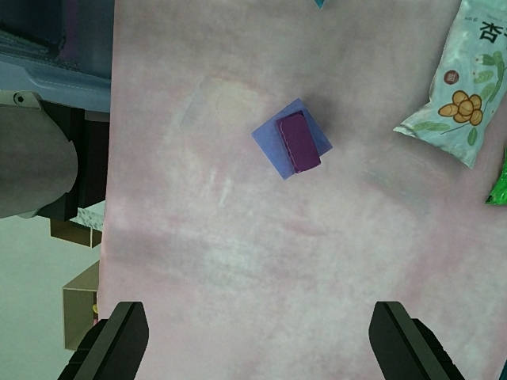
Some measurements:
> What is the longest dimension of the purple toy brick? Use metres.
I make the purple toy brick about 0.062m.
> Tell me how far into the scene the purple toy brick sits, measured from the camera. Use metres.
Roughly 0.262m.
